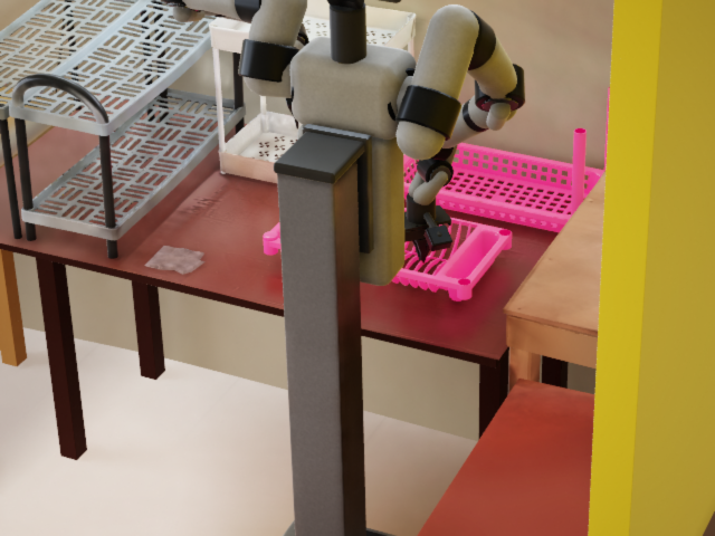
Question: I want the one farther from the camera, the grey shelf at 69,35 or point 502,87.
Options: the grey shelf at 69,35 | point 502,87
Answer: the grey shelf at 69,35

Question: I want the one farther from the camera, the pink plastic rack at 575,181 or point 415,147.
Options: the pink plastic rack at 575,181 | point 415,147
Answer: the pink plastic rack at 575,181

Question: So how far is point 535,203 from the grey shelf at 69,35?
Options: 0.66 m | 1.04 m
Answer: 1.04 m

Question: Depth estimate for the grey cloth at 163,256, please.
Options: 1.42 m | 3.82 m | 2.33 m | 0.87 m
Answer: 3.82 m

